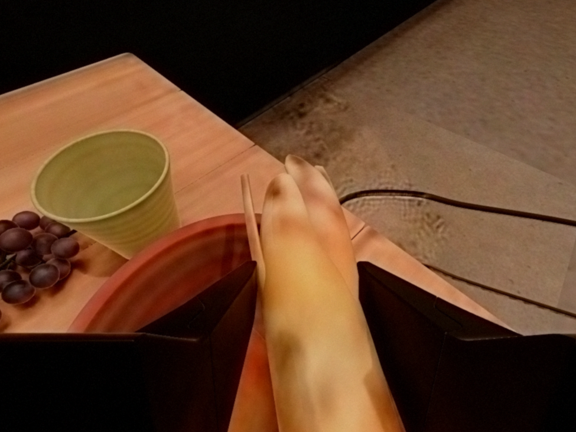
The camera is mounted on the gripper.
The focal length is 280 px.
Between the dark purple grapes at column 6, row 243 and the light green cup at column 129, row 195, the nearer to the camera turns out to be the dark purple grapes.
Between the spot at column 104, row 151 and the spot at column 198, row 235, the nearer to the camera turns out to be the spot at column 198, row 235.
Between the spot at column 253, row 392 and the spot at column 215, row 388, the nearer to the camera turns out to be the spot at column 215, row 388.
Between the spot at column 2, row 288 and the spot at column 288, row 348, the nearer to the camera turns out to be the spot at column 288, row 348.
The spot at column 165, row 172 is at a depth of 6.8 inches.
Straight-line distance, the light green cup at column 129, row 195 to the dark purple grapes at column 6, row 243: 3.1 inches.
